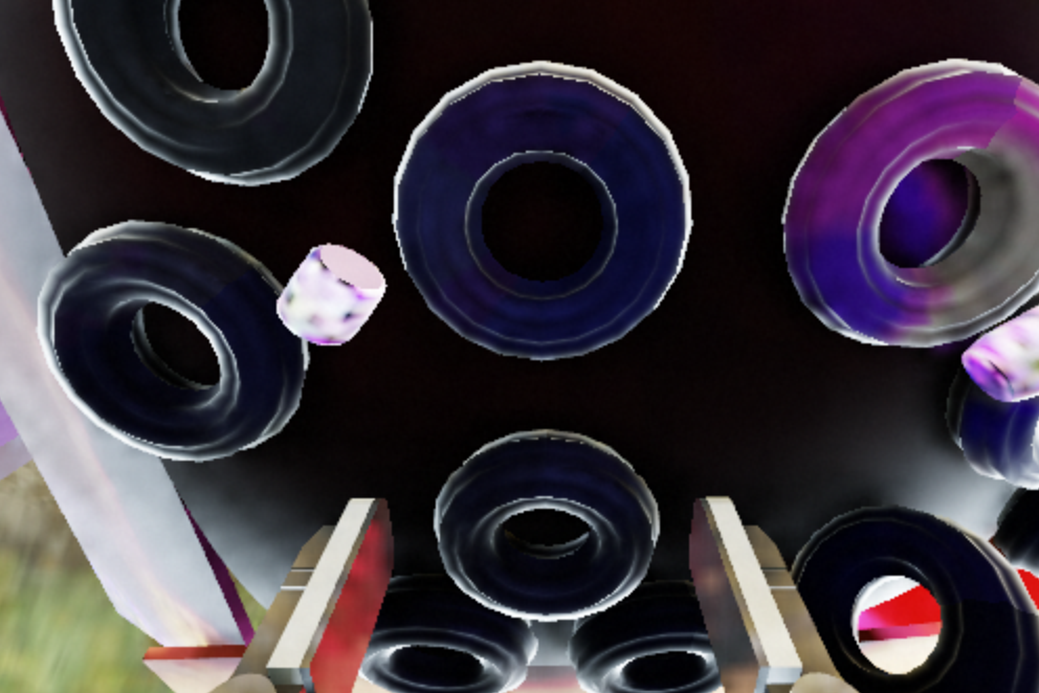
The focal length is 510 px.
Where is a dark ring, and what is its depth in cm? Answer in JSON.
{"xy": [556, 457], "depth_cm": 10.7}
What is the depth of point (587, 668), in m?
0.133
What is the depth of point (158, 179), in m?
0.102
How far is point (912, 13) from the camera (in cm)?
9.1
